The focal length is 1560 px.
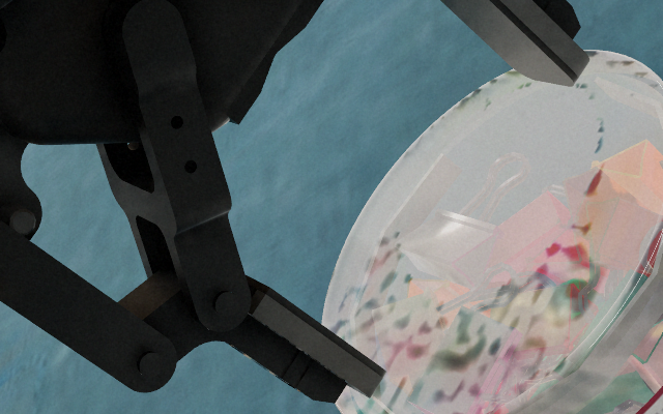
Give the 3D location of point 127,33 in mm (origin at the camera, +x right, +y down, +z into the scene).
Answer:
(-36, -31, 279)

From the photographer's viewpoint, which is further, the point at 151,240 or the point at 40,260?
the point at 151,240

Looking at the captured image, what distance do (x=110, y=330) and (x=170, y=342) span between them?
13 millimetres

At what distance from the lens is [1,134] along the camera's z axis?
0.286m

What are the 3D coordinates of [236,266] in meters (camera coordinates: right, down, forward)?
(-0.019, 0.012, 0.306)

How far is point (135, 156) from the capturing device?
0.317 metres

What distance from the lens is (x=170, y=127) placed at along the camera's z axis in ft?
0.947

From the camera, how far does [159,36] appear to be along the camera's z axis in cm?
28.2

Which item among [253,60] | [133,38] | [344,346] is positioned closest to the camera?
[133,38]

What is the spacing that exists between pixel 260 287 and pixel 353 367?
0.028 m

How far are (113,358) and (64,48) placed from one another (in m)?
0.060

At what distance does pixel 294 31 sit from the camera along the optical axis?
0.305 m

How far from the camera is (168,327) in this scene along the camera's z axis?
0.307m

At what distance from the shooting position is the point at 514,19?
12.94 inches

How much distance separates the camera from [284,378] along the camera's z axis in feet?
1.057

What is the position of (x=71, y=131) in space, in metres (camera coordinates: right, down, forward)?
(-0.048, -0.014, 0.287)

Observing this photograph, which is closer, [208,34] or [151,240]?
[208,34]

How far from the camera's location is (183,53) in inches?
11.20

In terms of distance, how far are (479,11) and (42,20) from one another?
101mm

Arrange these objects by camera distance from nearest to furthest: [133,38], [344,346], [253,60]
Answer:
[133,38] < [253,60] < [344,346]

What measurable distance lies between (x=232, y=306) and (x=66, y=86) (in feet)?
0.181

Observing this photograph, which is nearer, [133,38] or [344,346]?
[133,38]

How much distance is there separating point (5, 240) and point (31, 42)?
0.118ft
